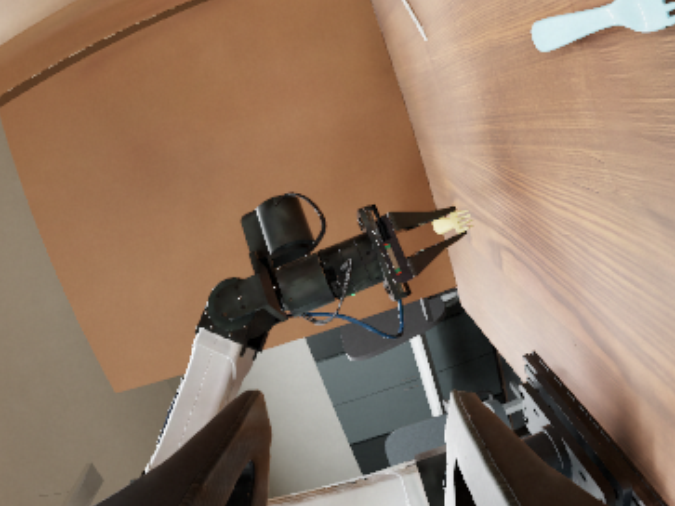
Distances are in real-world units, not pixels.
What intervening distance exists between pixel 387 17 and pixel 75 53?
0.588m

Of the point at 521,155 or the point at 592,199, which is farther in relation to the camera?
the point at 521,155

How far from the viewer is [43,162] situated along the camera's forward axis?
0.810 m

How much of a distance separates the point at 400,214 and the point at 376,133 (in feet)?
1.310

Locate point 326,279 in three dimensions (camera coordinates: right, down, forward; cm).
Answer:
(-1.1, 2.8, 48.4)

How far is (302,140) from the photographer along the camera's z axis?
0.832 metres

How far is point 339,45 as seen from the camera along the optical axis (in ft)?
2.594

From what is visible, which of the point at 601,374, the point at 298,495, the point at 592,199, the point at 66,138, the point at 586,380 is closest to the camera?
the point at 592,199

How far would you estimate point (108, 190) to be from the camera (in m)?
0.833

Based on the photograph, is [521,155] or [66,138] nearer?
[521,155]

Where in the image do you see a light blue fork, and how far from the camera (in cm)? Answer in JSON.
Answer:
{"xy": [638, 10], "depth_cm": 17.6}

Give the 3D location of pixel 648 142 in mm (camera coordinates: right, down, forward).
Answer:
(170, -61, 217)

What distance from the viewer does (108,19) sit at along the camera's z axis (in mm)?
750

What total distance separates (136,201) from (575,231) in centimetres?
76.0

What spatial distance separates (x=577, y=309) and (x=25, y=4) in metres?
0.953

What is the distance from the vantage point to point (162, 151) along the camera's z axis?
822 mm

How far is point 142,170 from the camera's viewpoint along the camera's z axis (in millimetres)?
828

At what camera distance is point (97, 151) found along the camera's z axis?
0.813 metres
